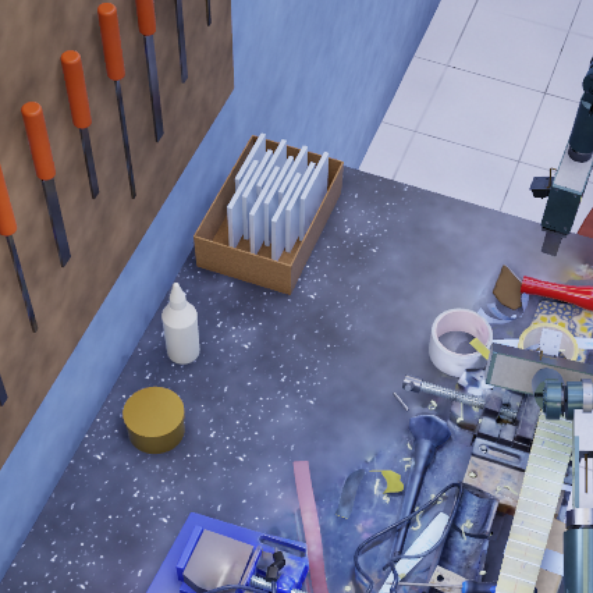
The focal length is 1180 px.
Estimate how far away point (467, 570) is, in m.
1.56
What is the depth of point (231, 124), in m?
2.00
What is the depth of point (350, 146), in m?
2.96
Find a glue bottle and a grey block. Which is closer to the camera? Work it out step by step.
Glue bottle: at (185, 336), depth ≈ 168.9 cm
Grey block: at (216, 554), depth ≈ 152.2 cm
Depths: 152.2 < 168.9
Closer: grey block
